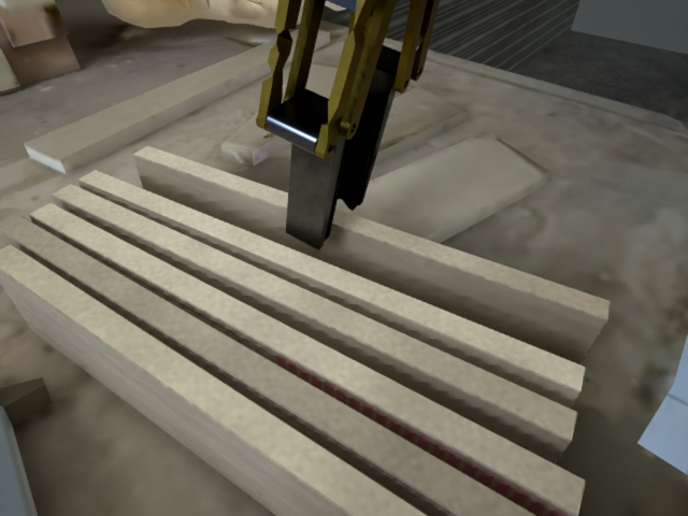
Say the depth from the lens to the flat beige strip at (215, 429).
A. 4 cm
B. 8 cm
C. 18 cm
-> C.
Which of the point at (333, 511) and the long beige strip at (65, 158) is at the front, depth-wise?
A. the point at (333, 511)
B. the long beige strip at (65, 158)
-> A.
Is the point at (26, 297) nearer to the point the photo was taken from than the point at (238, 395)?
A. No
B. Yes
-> A.
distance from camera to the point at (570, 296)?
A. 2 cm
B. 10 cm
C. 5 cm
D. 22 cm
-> D.
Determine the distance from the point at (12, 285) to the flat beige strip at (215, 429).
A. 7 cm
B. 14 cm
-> B.
